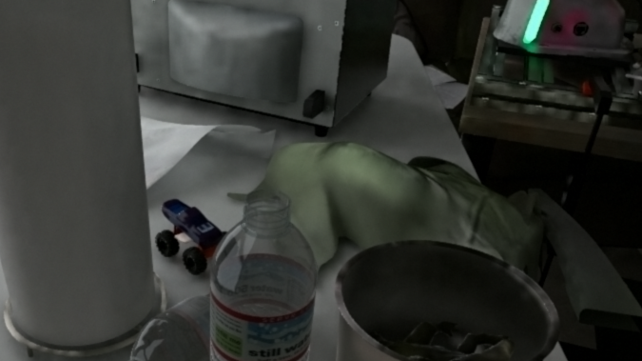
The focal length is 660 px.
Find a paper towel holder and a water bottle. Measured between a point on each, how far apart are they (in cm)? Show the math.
Paper towel holder: at (97, 351), depth: about 51.2 cm
Water bottle: at (248, 271), depth: about 35.2 cm
Difference in the image plane: about 13.3 cm
Depth difference = 51.2 - 35.2 = 16.0 cm
Distance = sqrt(difference in the image plane^2 + depth difference^2) = sqrt(13.3^2 + 16.0^2) = 20.8 cm
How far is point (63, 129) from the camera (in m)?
0.414
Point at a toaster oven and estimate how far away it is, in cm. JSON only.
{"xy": [273, 44], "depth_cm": 82.2}
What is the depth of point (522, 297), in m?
0.490
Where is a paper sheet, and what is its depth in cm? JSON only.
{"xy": [159, 139], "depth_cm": 82.9}
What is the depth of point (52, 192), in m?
0.437
